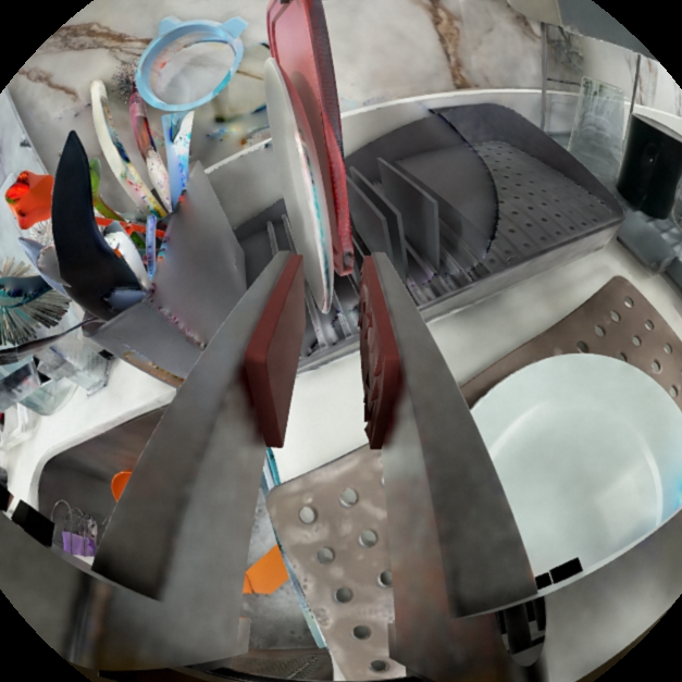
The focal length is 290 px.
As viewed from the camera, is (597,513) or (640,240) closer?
(597,513)

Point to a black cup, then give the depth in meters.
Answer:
(629, 184), 0.181 meters

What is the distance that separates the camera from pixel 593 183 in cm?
18.6

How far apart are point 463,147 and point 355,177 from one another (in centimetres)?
18.7

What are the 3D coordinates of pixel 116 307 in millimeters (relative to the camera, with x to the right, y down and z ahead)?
(-99, -15, 101)

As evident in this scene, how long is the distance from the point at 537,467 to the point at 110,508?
2.140 feet

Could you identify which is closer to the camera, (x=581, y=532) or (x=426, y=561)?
(x=426, y=561)

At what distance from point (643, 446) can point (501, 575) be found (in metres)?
0.205

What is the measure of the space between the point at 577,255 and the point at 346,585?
0.303 m

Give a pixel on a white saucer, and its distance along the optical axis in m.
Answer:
(283, 133), 0.187 m

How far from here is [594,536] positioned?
0.091 m

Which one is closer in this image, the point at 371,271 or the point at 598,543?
the point at 371,271

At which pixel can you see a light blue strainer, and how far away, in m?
(201, 64), 0.169 m

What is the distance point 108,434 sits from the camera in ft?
0.869

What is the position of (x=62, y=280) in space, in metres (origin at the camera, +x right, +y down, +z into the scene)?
(-0.098, -0.021, 0.067)

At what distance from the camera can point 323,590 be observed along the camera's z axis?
0.407ft

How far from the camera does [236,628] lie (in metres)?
0.022

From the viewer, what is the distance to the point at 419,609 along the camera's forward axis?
1.8cm

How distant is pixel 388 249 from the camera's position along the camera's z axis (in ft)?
0.597

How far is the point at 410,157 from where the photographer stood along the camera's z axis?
0.946 feet
